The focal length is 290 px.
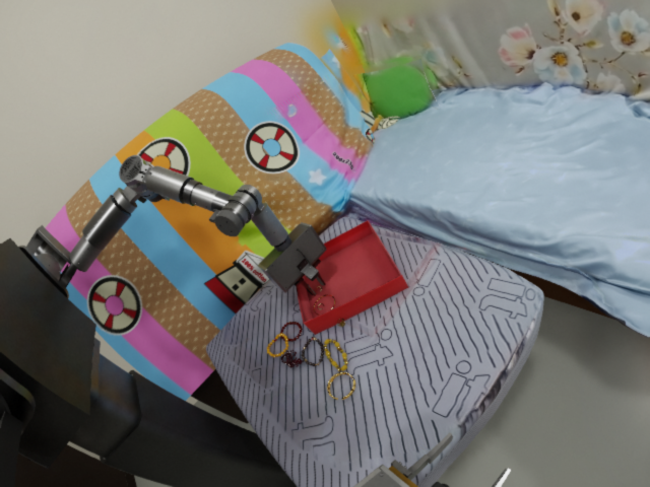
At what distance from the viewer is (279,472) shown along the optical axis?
56.1cm

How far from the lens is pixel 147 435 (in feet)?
1.119

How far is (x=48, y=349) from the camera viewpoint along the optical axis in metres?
0.249

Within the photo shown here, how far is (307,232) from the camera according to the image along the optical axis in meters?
0.663

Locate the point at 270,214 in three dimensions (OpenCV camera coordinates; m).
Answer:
(-0.115, -0.061, 0.596)

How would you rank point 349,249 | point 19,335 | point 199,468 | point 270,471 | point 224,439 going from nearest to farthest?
point 19,335 < point 199,468 < point 224,439 < point 270,471 < point 349,249

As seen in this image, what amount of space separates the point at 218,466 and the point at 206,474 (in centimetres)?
3.6

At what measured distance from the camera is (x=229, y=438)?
52.4 centimetres

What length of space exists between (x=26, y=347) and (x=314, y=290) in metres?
0.658

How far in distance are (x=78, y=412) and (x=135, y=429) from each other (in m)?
0.135

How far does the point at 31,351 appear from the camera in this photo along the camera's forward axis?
0.212 meters

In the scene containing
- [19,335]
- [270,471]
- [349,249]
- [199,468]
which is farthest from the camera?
[349,249]

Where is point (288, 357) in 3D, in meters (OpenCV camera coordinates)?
(-0.083, 0.264, 0.621)

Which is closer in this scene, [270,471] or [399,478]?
[399,478]

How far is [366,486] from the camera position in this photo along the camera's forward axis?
0.223 m

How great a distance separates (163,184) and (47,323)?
364 millimetres

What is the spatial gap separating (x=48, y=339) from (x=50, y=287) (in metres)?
0.154

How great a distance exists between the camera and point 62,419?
208 millimetres

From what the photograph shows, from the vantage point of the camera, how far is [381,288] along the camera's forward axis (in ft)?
1.974

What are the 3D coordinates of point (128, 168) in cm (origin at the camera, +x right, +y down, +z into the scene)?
(-47.1, -17.9, 55.8)

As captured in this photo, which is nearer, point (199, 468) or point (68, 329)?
point (68, 329)

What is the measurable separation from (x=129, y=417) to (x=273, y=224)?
0.474m

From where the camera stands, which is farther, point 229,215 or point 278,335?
point 278,335
